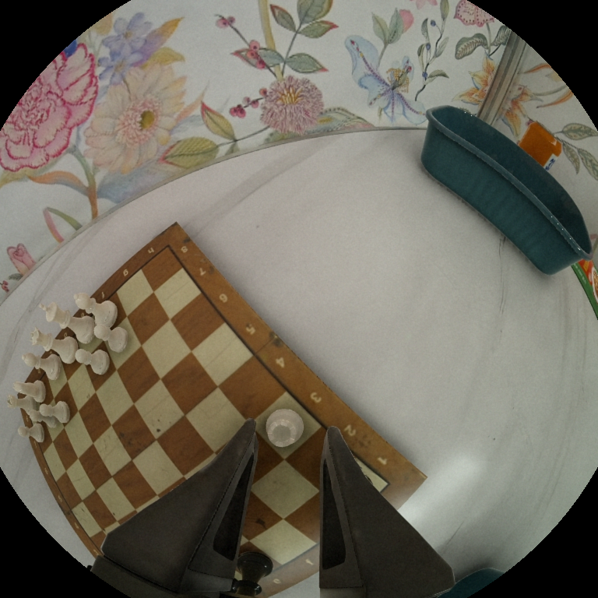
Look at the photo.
Estimate the distance between the camera and point (118, 394). Measure in centimetres. Tell me briefly. -> About 10.6 cm from the camera.
Check: point (115, 444) nearer than 5.7 cm to camera? -> No.
From where this photo was taken, how far away is point (58, 400)? Measure in centimetres. Tell me briefly. -> Roughly 9.8 cm from the viewpoint.
distance camera point (82, 451)
Measure in centimetres. Tell me briefly. -> Somewhere near 8.6 cm.
distance camera point (311, 408)
Measure in centimetres. Tell me briefly. -> 10.8 cm, roughly.
What distance separates point (118, 394) from point (115, 444)? Measure in centimetres. Answer in a sentence. -> They're about 3.3 cm apart.
Could you work out the distance between point (184, 294) and point (58, 400)? Measure in centimetres. Tell me briefly. -> Roughly 13.9 cm.
